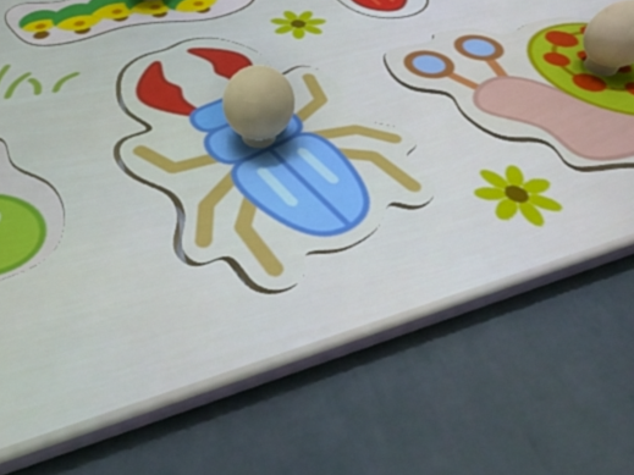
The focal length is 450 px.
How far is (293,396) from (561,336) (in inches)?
1.61

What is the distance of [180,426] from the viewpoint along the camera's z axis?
5.9 centimetres

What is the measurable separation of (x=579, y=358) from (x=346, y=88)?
6.2 centimetres

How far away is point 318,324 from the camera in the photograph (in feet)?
0.204

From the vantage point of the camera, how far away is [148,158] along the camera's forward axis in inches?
3.04

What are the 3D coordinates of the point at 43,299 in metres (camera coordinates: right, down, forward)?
(-0.039, 0.009, 0.059)

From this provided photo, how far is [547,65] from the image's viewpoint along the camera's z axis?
4.12 inches

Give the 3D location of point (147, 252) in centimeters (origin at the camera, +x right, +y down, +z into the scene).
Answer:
(-2.7, 0.2, 6.6)

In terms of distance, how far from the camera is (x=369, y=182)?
7.9 cm

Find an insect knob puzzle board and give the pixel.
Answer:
(109, 282)

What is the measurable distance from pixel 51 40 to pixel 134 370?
8.5 centimetres

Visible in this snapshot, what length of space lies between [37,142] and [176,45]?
4.0 centimetres

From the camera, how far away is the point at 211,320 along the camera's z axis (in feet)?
0.199

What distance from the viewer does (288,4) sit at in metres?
0.114

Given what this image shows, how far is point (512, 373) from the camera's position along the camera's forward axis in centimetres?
6.9
